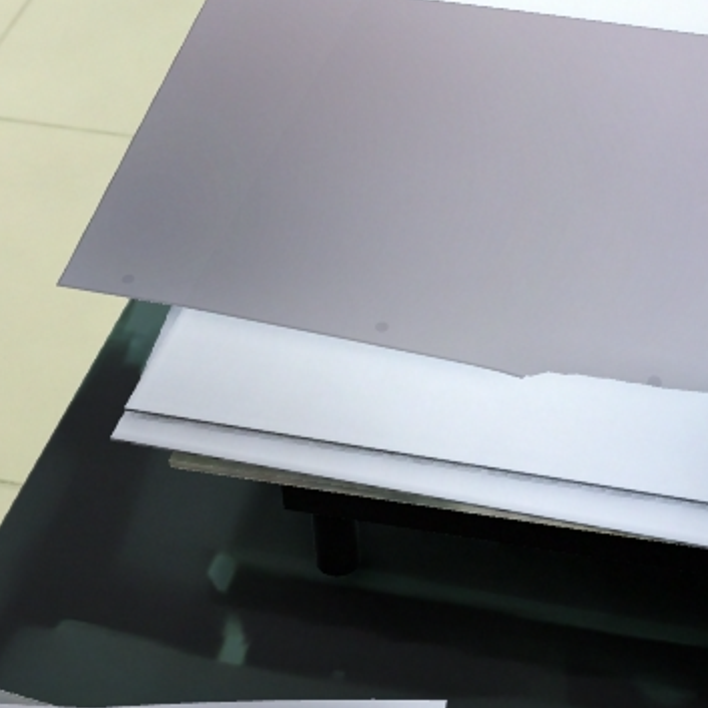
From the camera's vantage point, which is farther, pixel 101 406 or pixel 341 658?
pixel 101 406

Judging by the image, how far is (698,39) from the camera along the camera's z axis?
106.6cm

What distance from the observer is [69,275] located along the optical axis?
98.4 centimetres

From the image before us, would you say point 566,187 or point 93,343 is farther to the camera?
point 93,343

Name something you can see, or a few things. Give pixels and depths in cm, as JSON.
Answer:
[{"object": "white paper batch", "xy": [560, 412], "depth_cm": 91.2}]

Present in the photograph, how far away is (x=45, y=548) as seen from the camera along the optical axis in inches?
38.48

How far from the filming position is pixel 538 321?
945 millimetres

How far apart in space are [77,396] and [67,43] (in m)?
1.58

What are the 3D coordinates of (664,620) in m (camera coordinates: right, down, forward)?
(0.117, 0.101, 0.932)

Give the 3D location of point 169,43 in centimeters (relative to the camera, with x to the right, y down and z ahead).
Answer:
(-19.4, -32.6, 257.4)

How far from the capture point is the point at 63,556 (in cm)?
97.4

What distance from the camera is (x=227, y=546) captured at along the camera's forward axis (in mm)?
973

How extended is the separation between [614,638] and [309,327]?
0.17 m

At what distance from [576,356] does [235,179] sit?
6.90 inches

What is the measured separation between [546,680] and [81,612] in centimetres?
18.1

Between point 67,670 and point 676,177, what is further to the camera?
point 676,177

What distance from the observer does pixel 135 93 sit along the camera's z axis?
2506 millimetres

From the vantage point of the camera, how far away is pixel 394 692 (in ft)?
2.99
